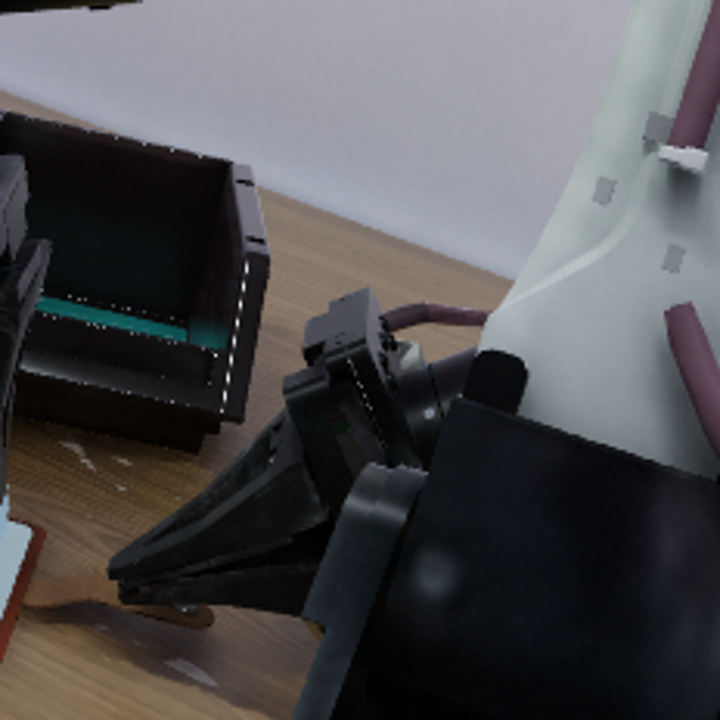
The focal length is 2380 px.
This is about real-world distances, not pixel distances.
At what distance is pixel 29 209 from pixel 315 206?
34.9 cm

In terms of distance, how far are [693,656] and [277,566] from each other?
0.243 metres

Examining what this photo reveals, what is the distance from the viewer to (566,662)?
1.492 ft

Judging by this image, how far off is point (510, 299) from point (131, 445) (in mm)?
446

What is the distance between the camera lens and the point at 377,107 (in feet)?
4.309

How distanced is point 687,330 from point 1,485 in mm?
331

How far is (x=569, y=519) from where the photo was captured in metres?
0.454

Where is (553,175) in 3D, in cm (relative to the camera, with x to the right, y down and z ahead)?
(10.3, -9.9, 127.5)

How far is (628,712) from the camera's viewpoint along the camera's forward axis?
17.87 inches

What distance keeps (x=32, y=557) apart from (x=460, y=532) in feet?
1.091

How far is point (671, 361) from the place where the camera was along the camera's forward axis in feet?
1.492

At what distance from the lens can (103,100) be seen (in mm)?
1391

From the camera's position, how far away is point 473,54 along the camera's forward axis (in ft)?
4.209

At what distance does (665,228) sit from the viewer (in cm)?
45.5

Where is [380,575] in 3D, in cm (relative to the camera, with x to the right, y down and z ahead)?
(0.4, 4.3, 47.3)

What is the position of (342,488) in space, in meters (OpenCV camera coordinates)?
(-0.005, 0.036, 0.662)

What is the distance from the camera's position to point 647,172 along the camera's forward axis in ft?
1.498
